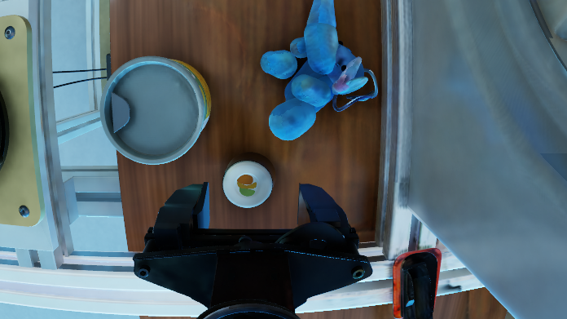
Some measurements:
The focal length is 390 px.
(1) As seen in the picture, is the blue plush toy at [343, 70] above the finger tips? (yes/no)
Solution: Yes.
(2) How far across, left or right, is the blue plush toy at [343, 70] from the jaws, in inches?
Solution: My estimate is 2.2 inches right.
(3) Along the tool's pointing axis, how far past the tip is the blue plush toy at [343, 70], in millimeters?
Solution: Estimated 43 millimeters.
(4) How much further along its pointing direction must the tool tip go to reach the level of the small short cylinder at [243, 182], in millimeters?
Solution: Approx. 49 millimeters.
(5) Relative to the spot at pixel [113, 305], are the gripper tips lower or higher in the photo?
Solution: The gripper tips are higher in the photo.
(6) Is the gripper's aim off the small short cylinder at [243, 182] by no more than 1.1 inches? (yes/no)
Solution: Yes.
